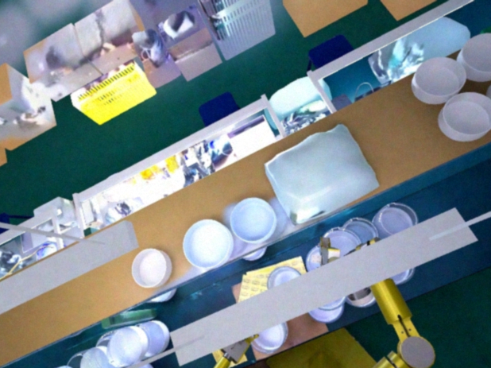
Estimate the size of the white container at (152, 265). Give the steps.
True span ≈ 17.4 cm
Edges: (131, 268), (171, 268)
Apparent span = 171 - 131 = 40 px
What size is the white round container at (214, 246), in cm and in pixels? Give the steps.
True span ≈ 20.4 cm
Edges: (197, 266), (219, 222)
Apparent span = √((219 - 197)² + (266 - 222)²) = 49 px
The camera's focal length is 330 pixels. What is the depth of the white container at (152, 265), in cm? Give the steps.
Depth = focal length · true span / apparent span = 330 · 17.4 / 40 = 143.5 cm
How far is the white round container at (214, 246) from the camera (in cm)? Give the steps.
Depth = focal length · true span / apparent span = 330 · 20.4 / 49 = 137.4 cm
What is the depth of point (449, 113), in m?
1.285
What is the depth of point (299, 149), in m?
1.312
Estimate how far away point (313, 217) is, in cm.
128.9
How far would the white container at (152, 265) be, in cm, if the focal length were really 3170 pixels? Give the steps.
Depth = focal length · true span / apparent span = 3170 · 17.4 / 40 = 1378.9 cm
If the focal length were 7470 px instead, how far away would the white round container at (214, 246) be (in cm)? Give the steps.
Depth = focal length · true span / apparent span = 7470 · 20.4 / 49 = 3110.0 cm
